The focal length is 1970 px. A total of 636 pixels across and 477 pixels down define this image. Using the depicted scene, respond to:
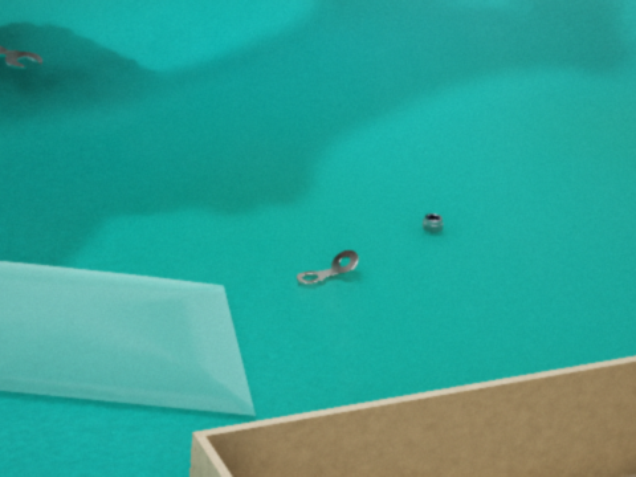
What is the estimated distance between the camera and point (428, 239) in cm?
68.1

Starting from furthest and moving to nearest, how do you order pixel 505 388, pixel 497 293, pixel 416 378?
pixel 497 293
pixel 416 378
pixel 505 388

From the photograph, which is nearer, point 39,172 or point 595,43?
point 39,172

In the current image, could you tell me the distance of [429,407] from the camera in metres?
0.51

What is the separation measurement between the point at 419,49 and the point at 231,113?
11.0 cm

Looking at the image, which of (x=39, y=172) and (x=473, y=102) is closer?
(x=39, y=172)

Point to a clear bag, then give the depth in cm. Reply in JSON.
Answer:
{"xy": [72, 337], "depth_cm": 59.3}

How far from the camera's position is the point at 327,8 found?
34.00 inches

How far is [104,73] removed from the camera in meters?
0.78

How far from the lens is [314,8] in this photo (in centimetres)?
86.2

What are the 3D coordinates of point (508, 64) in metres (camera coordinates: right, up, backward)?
(0.080, 0.073, -0.826)

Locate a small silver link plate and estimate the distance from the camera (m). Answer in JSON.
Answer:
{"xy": [325, 274], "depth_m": 0.649}

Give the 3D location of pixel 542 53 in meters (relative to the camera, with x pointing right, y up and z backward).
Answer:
(0.096, 0.079, -0.839)

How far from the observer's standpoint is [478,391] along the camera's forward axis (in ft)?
1.70

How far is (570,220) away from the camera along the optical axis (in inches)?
27.69

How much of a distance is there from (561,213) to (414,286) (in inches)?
3.27

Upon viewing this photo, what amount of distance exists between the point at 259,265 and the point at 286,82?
0.500ft

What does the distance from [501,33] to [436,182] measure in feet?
0.51

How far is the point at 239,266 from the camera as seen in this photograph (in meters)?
0.65
